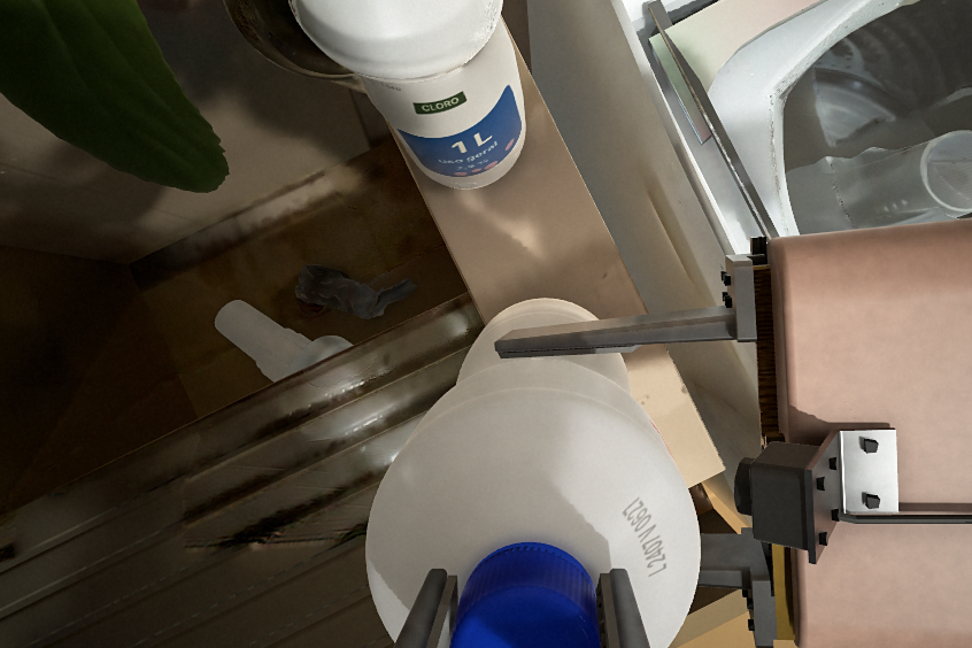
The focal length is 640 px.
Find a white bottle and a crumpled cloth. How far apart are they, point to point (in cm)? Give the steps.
White bottle: at (434, 44), depth: about 21.5 cm
Crumpled cloth: at (361, 295), depth: about 82.9 cm
Difference across the image: about 22.7 cm
Depth difference = 82.9 - 21.5 = 61.4 cm
Straight-line distance = sqrt(difference across the image^2 + depth difference^2) = sqrt(22.7^2 + 61.4^2) = 65.5 cm
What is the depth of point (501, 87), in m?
0.299
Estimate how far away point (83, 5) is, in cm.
15.3
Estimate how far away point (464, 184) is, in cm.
39.0
